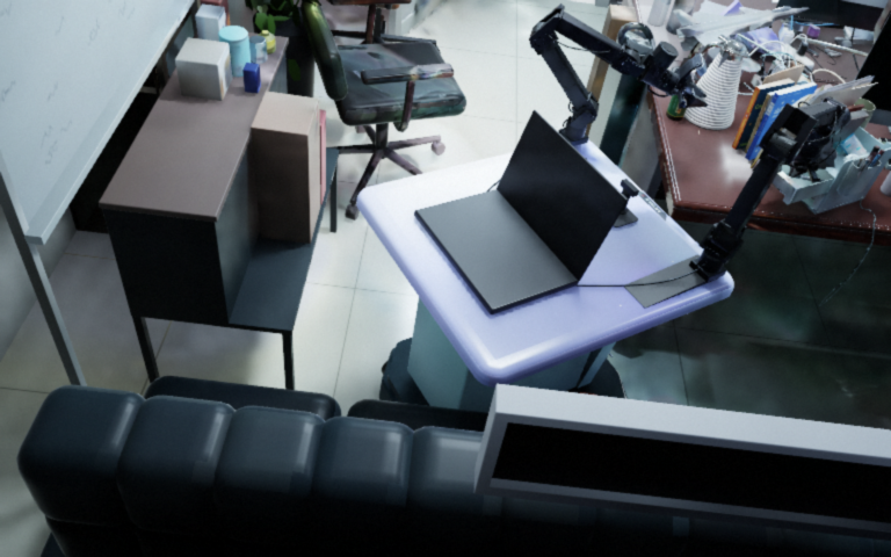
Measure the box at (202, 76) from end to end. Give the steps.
Actual span: about 16.5 cm
Opposite edges: (200, 98), (207, 40)
Apparent span = sqrt((207 - 200)^2 + (98 - 40)^2) = 58 px
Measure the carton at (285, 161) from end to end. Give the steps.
Actual span: about 45.7 cm
Opposite edges: (285, 94), (285, 240)
Apparent span = 240 - 94 = 146 px
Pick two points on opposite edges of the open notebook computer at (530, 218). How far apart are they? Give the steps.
Actual span: about 41.0 cm
Opposite edges: (461, 277), (593, 165)
Apparent span = sqrt((593 - 461)^2 + (277 - 165)^2) = 173 px
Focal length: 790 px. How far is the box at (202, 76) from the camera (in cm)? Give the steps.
Distance = focal length * actual span / apparent span = 790 * 16.5 / 58 = 224.7 cm
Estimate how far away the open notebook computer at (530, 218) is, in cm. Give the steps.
Distance = focal length * actual span / apparent span = 790 * 41.0 / 173 = 187.2 cm
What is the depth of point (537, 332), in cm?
182.3
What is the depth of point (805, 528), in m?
1.19
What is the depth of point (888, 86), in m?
2.41
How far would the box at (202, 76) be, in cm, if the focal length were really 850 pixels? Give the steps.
Distance = focal length * actual span / apparent span = 850 * 16.5 / 58 = 241.8 cm
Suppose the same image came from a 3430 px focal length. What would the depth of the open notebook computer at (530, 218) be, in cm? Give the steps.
Distance = focal length * actual span / apparent span = 3430 * 41.0 / 173 = 812.9 cm
